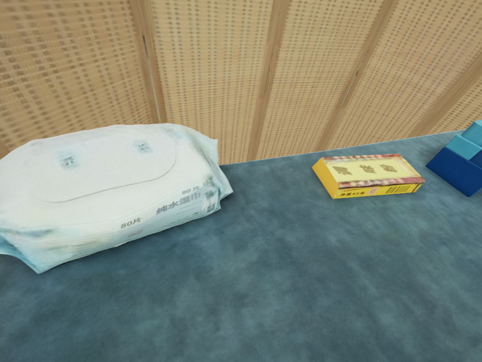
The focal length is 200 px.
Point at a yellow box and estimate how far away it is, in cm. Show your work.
Location: (336, 181)
Endpoints: (319, 178), (418, 173)
Apparent size = sqrt((418 - 319)^2 + (178 - 173)^2) = 99 px
Physical size ≈ 12.9 cm
Depth = focal length * physical size / apparent size = 200 * 12.9 / 99 = 26.1 cm
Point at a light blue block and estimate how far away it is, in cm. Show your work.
Location: (465, 140)
Endpoints: (463, 132), (478, 151)
Apparent size = sqrt((478 - 463)^2 + (151 - 132)^2) = 24 px
Physical size ≈ 3.0 cm
Depth = focal length * physical size / apparent size = 200 * 3.0 / 24 = 25.0 cm
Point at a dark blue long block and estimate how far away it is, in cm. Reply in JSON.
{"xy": [453, 174], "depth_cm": 28.2}
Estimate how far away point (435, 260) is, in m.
0.203
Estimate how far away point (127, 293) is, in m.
0.157
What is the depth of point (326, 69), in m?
0.977
